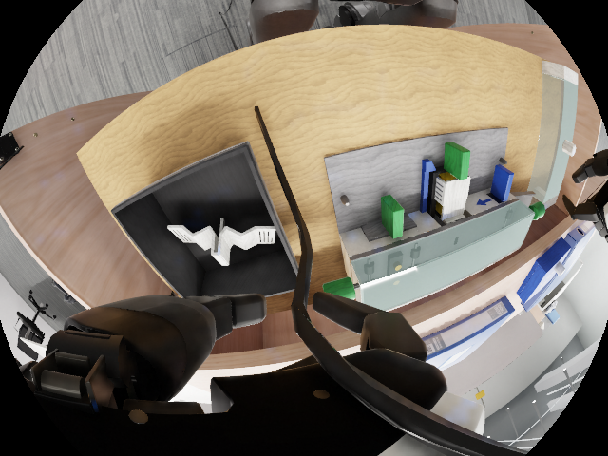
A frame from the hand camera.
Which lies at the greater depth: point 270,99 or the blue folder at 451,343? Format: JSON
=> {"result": "blue folder at 451,343"}
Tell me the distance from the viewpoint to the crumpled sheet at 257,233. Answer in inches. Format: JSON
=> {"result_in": 8.2}
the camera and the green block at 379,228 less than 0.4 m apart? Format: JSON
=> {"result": true}
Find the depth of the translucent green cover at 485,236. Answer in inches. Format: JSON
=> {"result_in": 7.4}
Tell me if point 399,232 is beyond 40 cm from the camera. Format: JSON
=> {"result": false}
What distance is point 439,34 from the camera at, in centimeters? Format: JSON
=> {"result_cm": 12.8}
